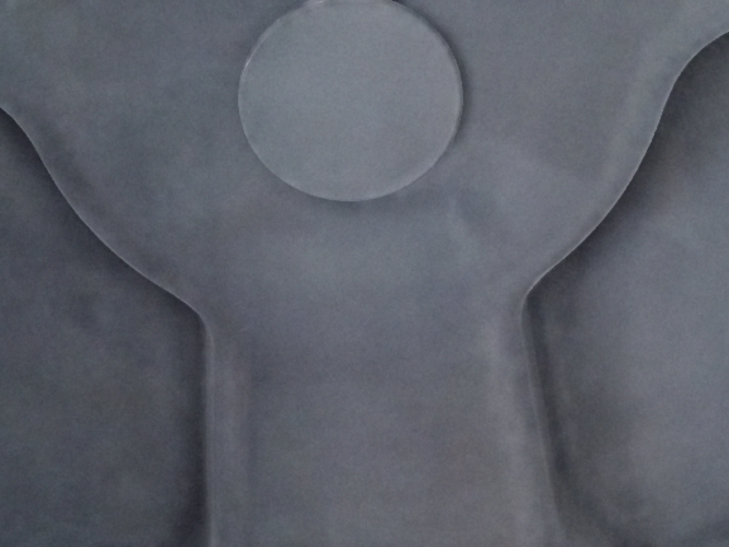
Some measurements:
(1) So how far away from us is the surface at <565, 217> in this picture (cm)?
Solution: Around 13.9 cm.
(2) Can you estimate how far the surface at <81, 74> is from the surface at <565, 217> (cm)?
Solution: Around 5.9 cm.
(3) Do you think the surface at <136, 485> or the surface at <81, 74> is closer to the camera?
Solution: The surface at <81, 74>.
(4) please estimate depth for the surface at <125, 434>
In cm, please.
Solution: Around 17.7 cm.
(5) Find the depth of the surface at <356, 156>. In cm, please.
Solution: Around 13.2 cm.
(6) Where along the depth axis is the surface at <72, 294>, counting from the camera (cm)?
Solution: Around 16.3 cm.
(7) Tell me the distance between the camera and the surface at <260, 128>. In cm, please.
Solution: Around 13.0 cm.
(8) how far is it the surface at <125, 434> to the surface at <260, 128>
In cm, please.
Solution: Around 6.8 cm.
